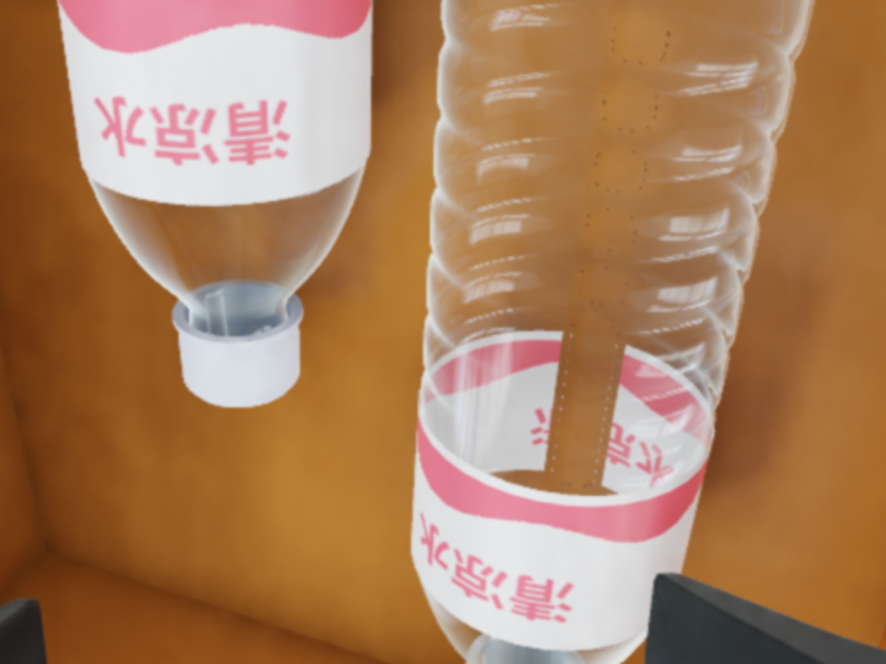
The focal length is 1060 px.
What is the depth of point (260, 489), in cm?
34.6
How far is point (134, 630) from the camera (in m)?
0.377
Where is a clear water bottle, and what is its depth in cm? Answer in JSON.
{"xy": [538, 545], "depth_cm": 22.5}
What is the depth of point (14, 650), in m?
0.120
